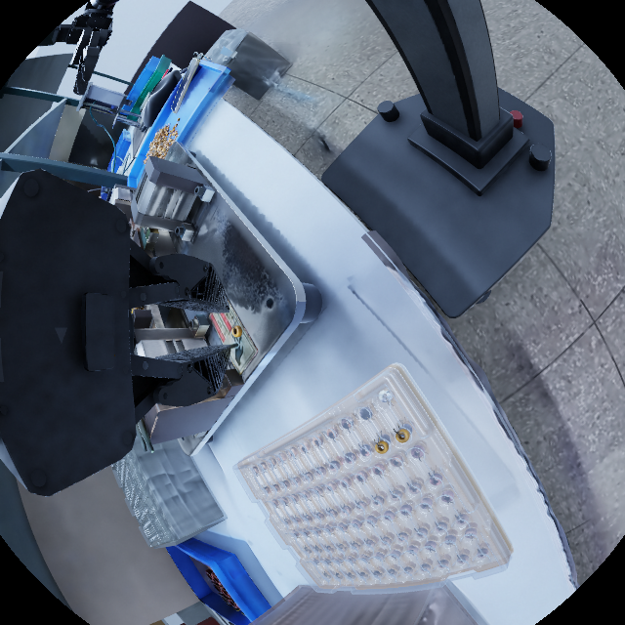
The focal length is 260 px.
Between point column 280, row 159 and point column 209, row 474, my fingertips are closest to point column 280, row 159.
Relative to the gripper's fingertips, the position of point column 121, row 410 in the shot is lower.
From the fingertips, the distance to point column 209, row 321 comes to 5.6 centimetres.
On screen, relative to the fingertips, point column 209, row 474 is lower.
